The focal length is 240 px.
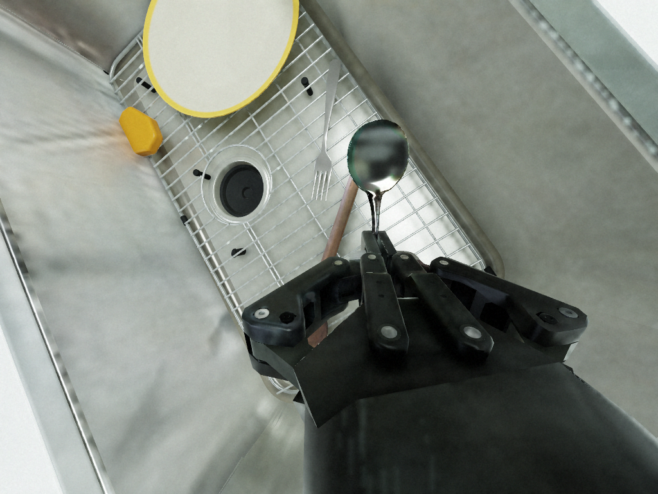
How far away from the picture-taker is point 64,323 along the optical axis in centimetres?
22.3

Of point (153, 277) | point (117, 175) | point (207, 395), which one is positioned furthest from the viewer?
point (117, 175)

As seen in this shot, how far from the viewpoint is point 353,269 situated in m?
0.127

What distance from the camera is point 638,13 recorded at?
0.322ft

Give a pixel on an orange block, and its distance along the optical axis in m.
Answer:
(139, 125), 0.406 m

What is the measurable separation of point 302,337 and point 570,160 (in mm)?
194

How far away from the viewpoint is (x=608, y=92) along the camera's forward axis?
117 mm

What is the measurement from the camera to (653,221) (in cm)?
13.1

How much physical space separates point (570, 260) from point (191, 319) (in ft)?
1.396

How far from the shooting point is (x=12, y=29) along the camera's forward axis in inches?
13.12

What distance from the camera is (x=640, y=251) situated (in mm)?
146

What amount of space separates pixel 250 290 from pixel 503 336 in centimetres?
38.8

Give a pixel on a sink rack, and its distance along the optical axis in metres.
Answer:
(184, 220), 0.408 metres

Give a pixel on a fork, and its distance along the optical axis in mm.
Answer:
[325,163], 344 mm

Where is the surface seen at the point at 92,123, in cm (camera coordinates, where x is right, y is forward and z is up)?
(-35.6, 36.6, 18.6)

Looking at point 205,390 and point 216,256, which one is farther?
point 216,256

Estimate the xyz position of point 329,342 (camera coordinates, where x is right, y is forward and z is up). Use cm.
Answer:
(0.0, 8.0, -3.2)

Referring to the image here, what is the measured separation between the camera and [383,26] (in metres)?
0.251

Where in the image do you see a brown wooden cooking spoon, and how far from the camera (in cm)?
(342, 217), 33.5 cm

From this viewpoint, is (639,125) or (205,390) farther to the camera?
(205,390)

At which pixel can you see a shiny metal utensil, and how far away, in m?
(386, 142), 0.153 m

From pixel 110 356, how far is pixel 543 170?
41.0cm
